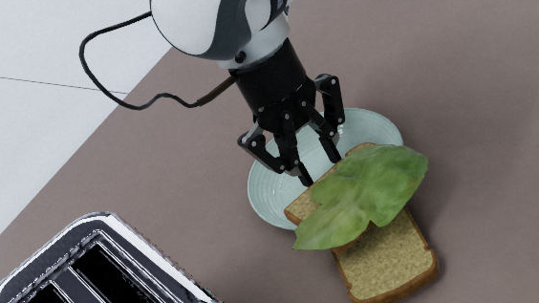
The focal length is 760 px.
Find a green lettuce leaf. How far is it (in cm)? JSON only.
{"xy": [362, 196], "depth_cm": 82.7}
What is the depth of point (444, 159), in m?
0.915
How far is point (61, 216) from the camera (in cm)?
105.1
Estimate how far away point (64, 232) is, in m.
0.737
